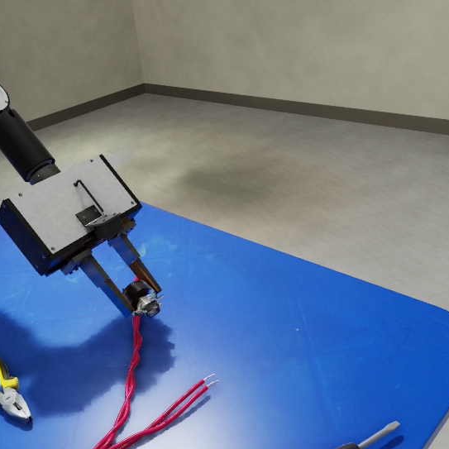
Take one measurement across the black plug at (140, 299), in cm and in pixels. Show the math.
True span ≈ 4.8 cm
Endpoints: (125, 288), (158, 312)
Span in pixels = √((158 − 125)² + (312 − 288)²) = 41 px
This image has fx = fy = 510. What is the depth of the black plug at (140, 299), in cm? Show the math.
Distance from the camera = focal length × true span / span in pixels = 510 × 4.8 / 41 = 59.7 cm
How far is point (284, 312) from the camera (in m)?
0.630
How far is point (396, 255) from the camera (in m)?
2.048
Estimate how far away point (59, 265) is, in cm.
56.4
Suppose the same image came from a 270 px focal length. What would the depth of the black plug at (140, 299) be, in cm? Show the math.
Distance from the camera = focal length × true span / span in pixels = 270 × 4.8 / 41 = 31.6 cm
